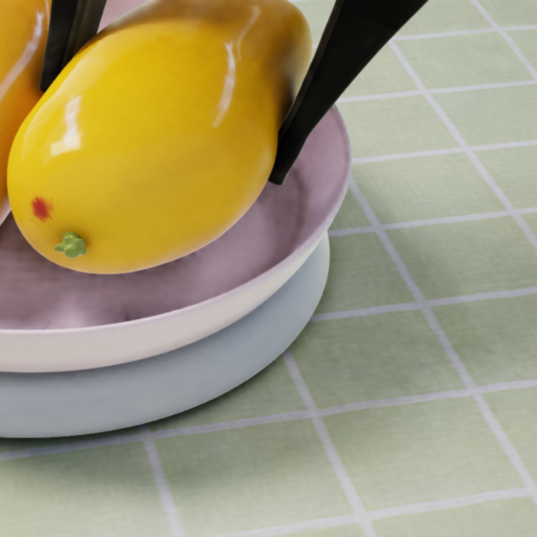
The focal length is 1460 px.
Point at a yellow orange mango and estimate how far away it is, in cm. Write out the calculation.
Position in the image: (107, 185)
Edge pixels: (73, 58), (257, 197)
Size in pixels = sqrt((257 - 73)**2 + (197 - 58)**2) = 231 px
Physical size ~ 6.1 cm
Depth = focal length * physical size / size in pixels = 1460 * 6.1 / 231 = 38.6 cm
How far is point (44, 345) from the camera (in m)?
0.358
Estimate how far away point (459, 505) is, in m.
0.377
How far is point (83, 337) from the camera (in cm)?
35.8
